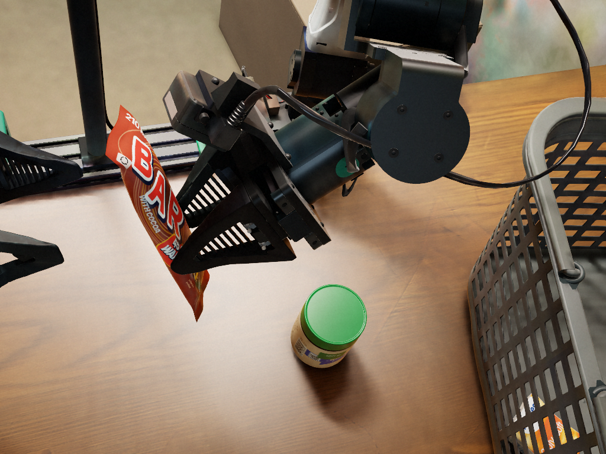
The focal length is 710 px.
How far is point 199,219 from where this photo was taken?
0.523 m

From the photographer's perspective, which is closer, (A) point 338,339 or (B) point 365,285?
(A) point 338,339

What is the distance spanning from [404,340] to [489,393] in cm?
11.0

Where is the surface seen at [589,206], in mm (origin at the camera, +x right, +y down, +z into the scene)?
(312, -22, 769)

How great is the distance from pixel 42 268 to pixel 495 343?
0.459 m

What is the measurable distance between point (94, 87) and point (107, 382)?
0.300 metres

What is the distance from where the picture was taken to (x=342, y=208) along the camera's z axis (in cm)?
86.6

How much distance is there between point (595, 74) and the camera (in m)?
1.049

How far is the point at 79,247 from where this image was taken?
783 mm

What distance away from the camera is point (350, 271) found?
829 mm

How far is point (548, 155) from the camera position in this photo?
67.1 cm

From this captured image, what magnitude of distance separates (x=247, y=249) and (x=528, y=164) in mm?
265

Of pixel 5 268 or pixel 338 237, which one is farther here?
pixel 338 237

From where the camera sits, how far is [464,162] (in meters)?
0.932

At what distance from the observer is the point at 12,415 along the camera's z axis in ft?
2.271

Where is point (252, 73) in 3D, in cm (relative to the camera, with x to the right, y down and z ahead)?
(-12.9, -39.0, 179.2)
